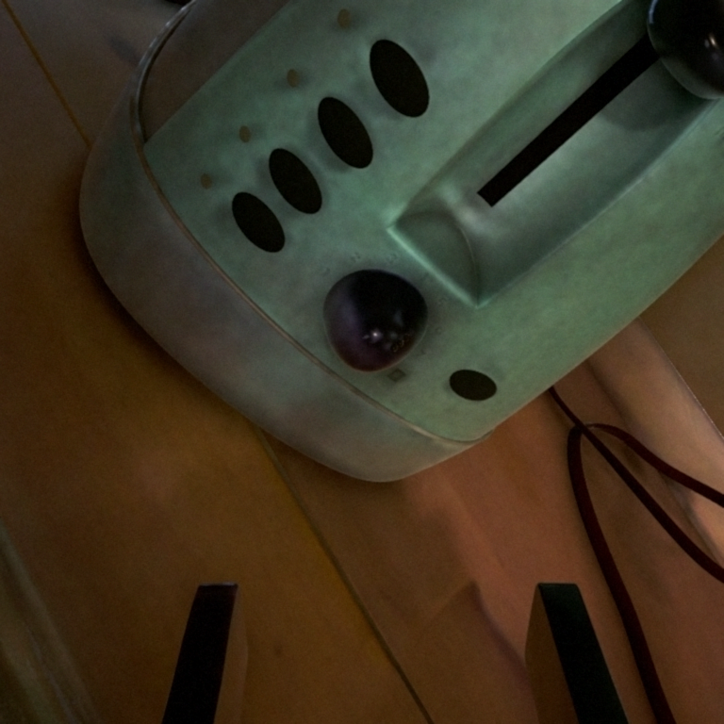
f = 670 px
Q1. For the log: distance between the surface at (x=424, y=441) and the power cord seen at (x=588, y=513)? Use a full sentence.
A1. Taking depth into account, the surface at (x=424, y=441) and the power cord seen at (x=588, y=513) are 168 mm apart.

Q2. Quick one: depth of the power cord seen at (x=588, y=513)? Use a full sentence.
A2. The z-distance from the camera to the power cord seen at (x=588, y=513) is 330 mm.

Q3. Say the depth of the surface at (x=416, y=486). Use a full sentence.
A3. In this image, the depth of the surface at (x=416, y=486) is roughly 250 mm.

Q4. How much distance separates the camera from the surface at (x=424, y=441)? Use a full sentence.
A4. The camera sees the surface at (x=424, y=441) at a depth of 199 mm.

Q5. Can you tell how far the surface at (x=377, y=636) is from the camera? Use a full sentence.
A5. Relative to the camera, the surface at (x=377, y=636) sits at a depth of 198 mm.

Q6. The surface at (x=655, y=722): more than 170 mm from the lens or not?
A6. yes

Q7. distance between the surface at (x=550, y=261) and the surface at (x=655, y=722)? Use a full sentence.
A7. distance from the surface at (x=550, y=261) to the surface at (x=655, y=722) is roughly 229 mm

Q8. Note to self: check how much farther the surface at (x=617, y=561) is from the camera than the surface at (x=550, y=261). Use a full sentence.
A8. From the camera, the surface at (x=617, y=561) is more distant than the surface at (x=550, y=261) by 180 mm.

